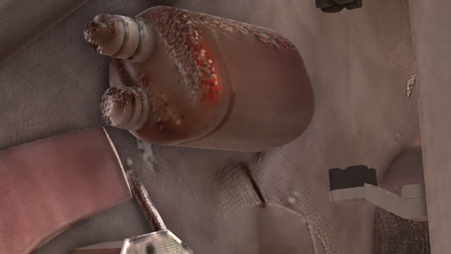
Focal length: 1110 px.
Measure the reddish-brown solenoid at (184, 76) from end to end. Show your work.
Real size ≈ 9.4 cm
Edges: (109, 70), (313, 88)
Apparent size = √((313 - 109)² + (88 - 70)²) = 205 px
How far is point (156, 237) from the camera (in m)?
0.451
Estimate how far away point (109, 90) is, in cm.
46.8
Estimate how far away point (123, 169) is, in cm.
45.9
